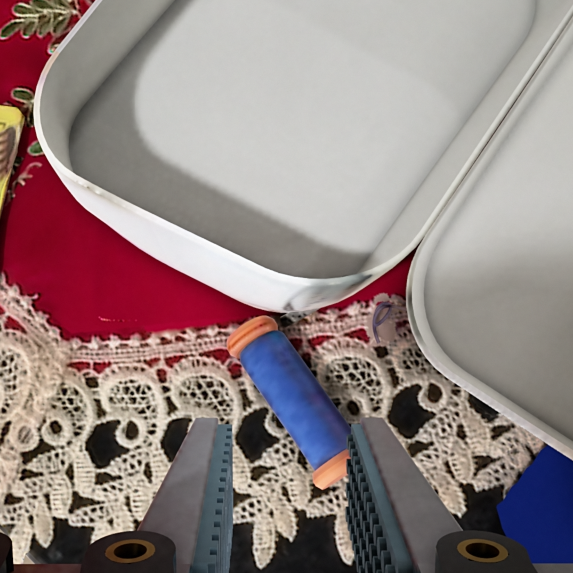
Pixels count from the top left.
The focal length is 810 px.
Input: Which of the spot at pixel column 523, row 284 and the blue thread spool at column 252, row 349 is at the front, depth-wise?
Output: The spot at pixel column 523, row 284
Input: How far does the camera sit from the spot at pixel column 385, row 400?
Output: 27.4 cm
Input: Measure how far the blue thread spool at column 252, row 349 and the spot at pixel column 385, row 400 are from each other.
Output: 4.9 cm
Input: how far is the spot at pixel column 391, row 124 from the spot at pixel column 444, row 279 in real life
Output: 8.2 cm
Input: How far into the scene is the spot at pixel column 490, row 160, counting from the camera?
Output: 25.4 cm
